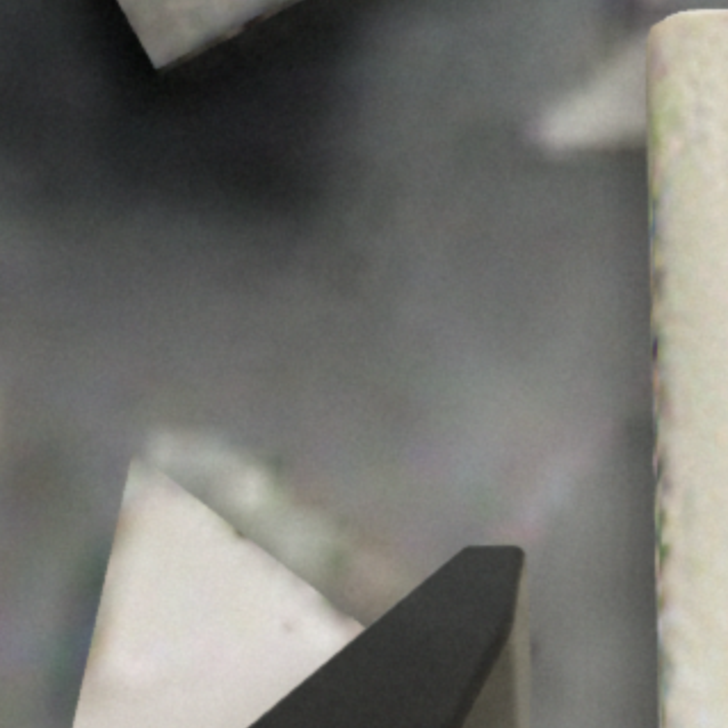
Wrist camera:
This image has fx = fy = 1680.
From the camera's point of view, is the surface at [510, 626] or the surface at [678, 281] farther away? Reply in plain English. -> That would be the surface at [678, 281].
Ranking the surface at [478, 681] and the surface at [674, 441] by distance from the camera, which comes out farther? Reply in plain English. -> That's the surface at [674, 441].
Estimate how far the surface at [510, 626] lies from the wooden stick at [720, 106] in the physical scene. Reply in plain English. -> roughly 50 millimeters
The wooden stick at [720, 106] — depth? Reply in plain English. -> Depth: 125 millimeters.
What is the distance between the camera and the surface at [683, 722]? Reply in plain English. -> The depth is 112 millimeters.
